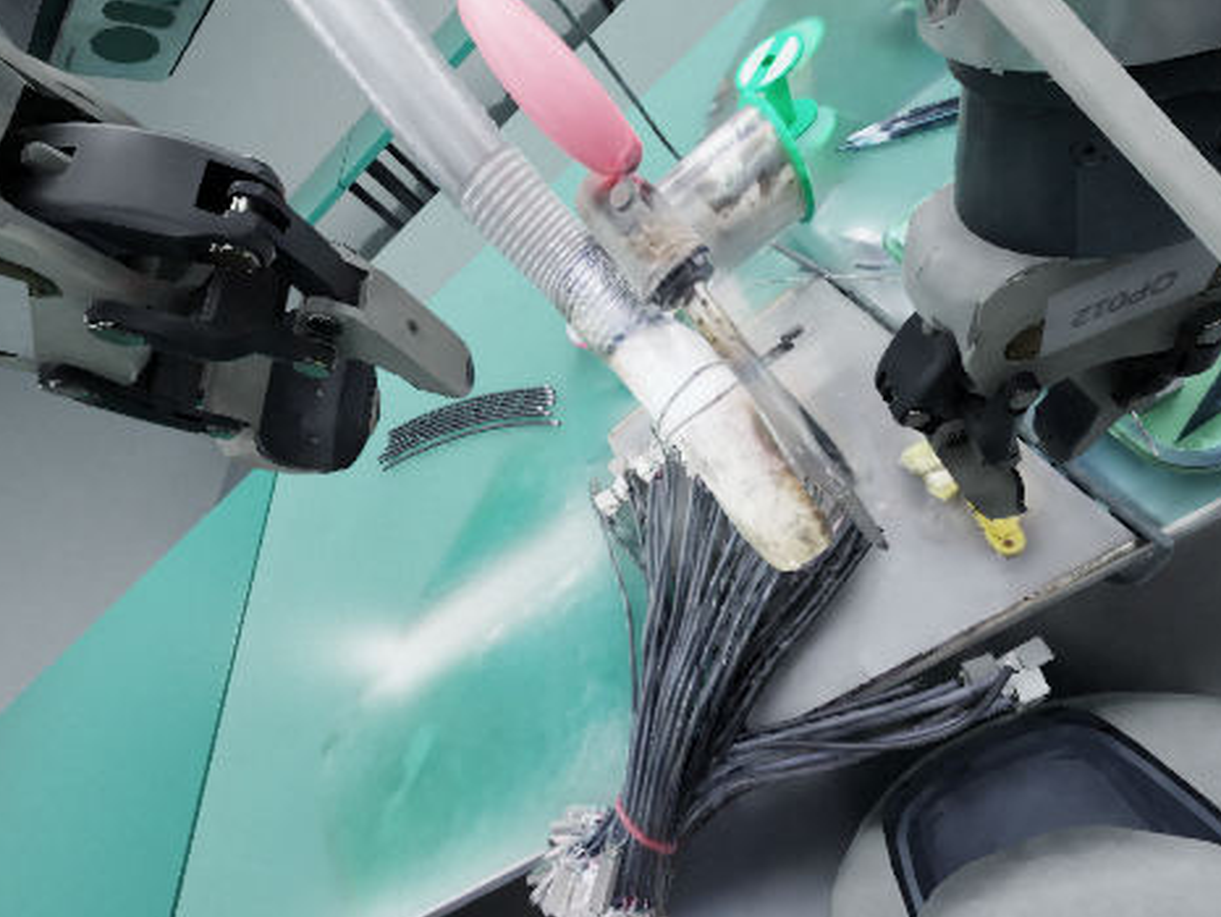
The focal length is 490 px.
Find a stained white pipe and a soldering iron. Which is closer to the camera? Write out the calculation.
Stained white pipe: pixel (782, 533), depth ~ 19.2 cm
Soldering iron: pixel (486, 3), depth ~ 15.6 cm
Comparison: 15.6 < 19.2
Closer: soldering iron
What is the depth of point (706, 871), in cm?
91.8
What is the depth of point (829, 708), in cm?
23.6
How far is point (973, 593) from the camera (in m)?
0.23
